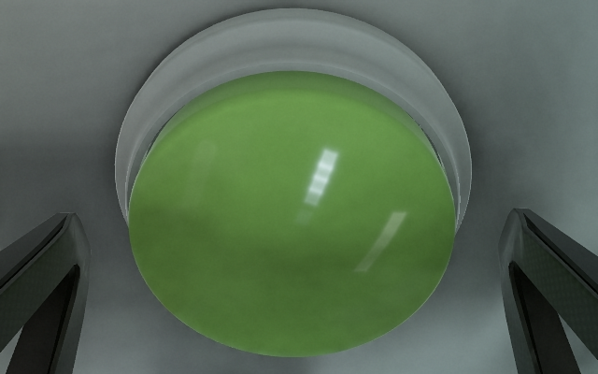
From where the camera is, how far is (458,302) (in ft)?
0.524

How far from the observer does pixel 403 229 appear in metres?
0.106

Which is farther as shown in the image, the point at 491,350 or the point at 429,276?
the point at 491,350

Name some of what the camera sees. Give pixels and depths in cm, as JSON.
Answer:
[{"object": "green button", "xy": [232, 174], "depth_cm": 10.0}]

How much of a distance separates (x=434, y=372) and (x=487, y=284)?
0.129 ft

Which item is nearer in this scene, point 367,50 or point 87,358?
point 367,50

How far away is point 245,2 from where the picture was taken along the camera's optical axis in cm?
11.5

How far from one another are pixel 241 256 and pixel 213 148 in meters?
0.023

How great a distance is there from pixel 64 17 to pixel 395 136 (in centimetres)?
7.7

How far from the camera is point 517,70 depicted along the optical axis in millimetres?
123

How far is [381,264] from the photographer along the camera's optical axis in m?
0.109

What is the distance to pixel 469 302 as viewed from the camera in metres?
0.160

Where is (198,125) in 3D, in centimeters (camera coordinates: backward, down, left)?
(-9.8, -1.1, 1.9)

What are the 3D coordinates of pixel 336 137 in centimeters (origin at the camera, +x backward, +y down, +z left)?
(-9.8, -0.9, -0.7)

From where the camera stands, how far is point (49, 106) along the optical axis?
0.128 metres

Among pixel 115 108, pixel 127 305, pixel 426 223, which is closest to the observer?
pixel 426 223

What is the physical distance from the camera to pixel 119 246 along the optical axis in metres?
0.150
